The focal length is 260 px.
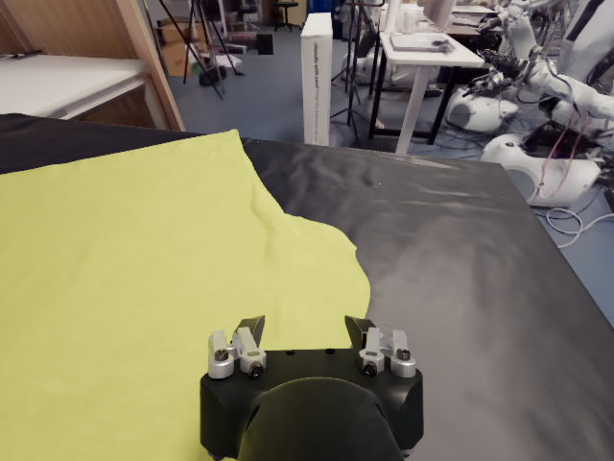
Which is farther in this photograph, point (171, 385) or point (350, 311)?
point (350, 311)

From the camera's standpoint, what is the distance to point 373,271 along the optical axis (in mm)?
326

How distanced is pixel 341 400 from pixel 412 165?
499mm

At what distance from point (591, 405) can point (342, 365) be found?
27.0 centimetres

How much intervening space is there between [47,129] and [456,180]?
900mm

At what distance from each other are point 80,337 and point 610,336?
0.541 m

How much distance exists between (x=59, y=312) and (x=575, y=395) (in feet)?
1.682

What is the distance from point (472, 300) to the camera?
11.72 inches

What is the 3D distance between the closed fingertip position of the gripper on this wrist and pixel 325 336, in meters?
0.055

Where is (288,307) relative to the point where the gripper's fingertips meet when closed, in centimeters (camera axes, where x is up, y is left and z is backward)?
(-0.9, 1.9, -6.0)

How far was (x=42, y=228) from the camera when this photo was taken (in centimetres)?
37.6

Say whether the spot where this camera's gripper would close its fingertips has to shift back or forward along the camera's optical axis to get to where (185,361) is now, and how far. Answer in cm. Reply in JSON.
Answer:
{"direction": "forward", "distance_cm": 2.2}

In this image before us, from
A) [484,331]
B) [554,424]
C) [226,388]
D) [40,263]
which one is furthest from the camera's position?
[40,263]

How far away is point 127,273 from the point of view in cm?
32.0

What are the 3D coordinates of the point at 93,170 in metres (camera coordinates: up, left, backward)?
(0.111, 0.395, -0.483)

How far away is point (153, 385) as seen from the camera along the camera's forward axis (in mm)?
233

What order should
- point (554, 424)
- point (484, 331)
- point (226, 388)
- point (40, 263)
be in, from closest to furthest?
point (226, 388) < point (554, 424) < point (484, 331) < point (40, 263)

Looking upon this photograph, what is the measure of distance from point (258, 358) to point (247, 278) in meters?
0.212

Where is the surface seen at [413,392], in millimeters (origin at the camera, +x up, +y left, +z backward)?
(-63, -41, -101)

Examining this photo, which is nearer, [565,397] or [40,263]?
[565,397]

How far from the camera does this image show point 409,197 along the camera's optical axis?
432mm

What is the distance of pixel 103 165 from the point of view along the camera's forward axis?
1.625 feet

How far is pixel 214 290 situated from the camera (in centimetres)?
30.3

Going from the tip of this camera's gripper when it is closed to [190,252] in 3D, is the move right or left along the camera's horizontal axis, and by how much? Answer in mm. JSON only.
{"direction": "left", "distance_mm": 152}

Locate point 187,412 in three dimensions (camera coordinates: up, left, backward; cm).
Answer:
(-15.3, 10.0, -21.9)

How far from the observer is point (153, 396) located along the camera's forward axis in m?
0.228
